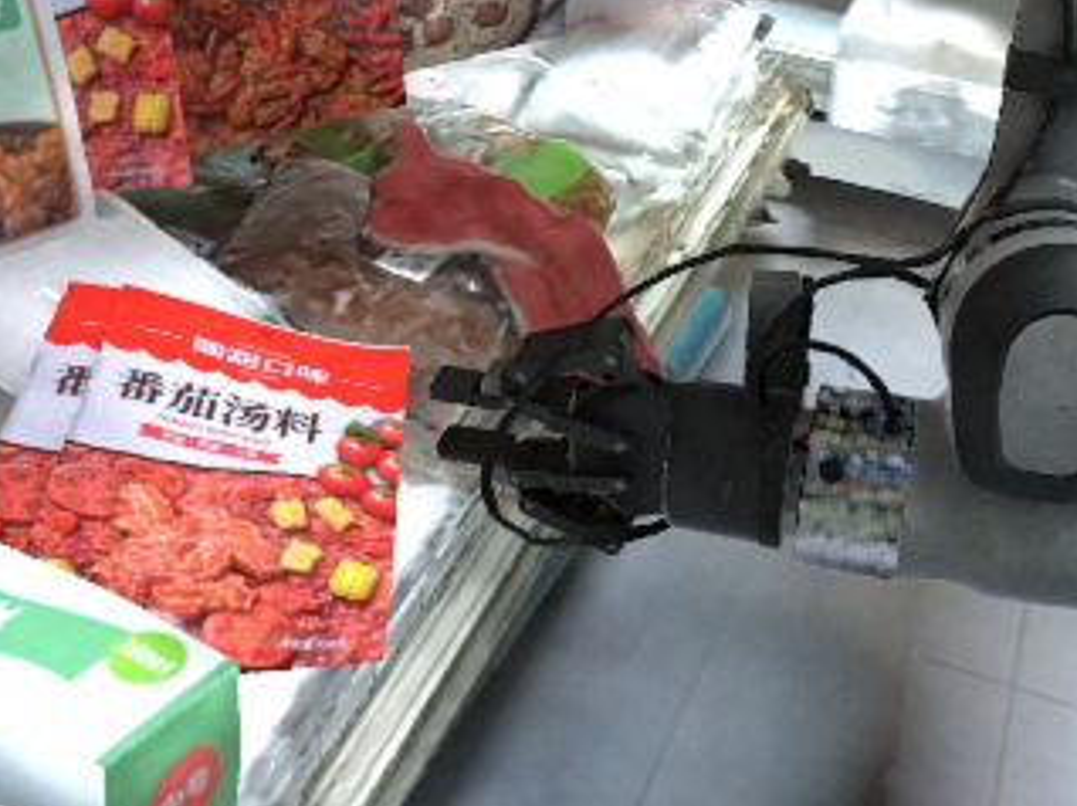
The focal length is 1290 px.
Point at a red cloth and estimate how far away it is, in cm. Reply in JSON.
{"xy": [513, 238], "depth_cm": 76.6}
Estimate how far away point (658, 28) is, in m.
1.059
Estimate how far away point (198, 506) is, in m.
0.567
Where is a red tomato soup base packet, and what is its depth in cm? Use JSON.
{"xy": [228, 546], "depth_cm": 55.3}
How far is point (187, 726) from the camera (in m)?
0.430
